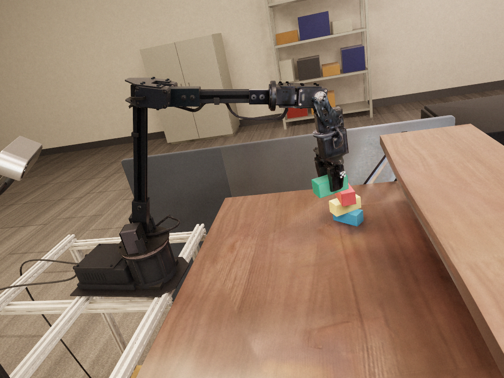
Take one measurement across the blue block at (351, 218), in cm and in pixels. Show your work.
Real size ≈ 5.2 cm
Opposite edges: (339, 221), (363, 216)
Size in the image = √((363 - 339)² + (221 - 216)²) = 25 px
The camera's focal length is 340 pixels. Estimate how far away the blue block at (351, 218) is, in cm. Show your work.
Distance = focal length · real size / size in the image = 340 · 5.2 / 25 = 70.7 cm
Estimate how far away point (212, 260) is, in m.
0.710
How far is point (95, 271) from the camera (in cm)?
67.7
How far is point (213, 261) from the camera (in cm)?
70.8
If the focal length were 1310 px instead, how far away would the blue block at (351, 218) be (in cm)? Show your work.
Distance = focal length · real size / size in the image = 1310 · 5.2 / 25 = 272.5 cm
